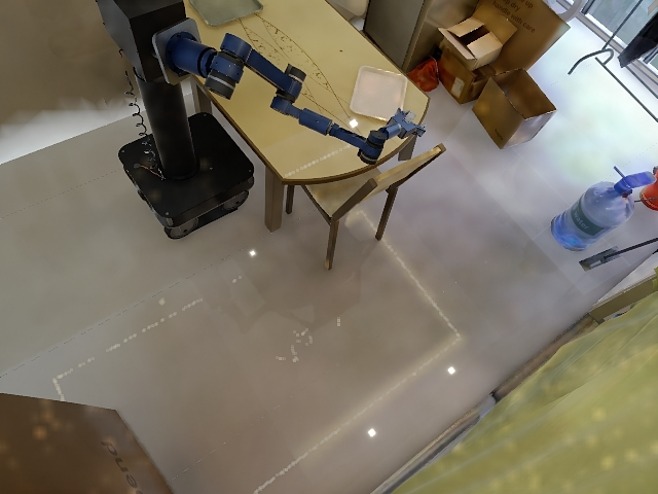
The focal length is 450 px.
Question: When you look at this picture and think about how far things are from the camera, which would you say is nearer, the wooden chair at (341,199) or the blue water jug at (594,205)?
Answer: The wooden chair

Question: Determine the additional camera distance of the open brown carton at (526,111) over the white tray at (374,97).
Answer: 106 cm

Question: Give me the difference in range between point (252,102) and point (589,478), the first being farther.
Answer: 121 cm

Question: Pick the nearer of point (239,86) and point (494,464).
Answer: Point (494,464)

Question: Give an estimate of the distance between the wooden chair at (341,199) and the white tray at (374,97).
Answer: 48 cm

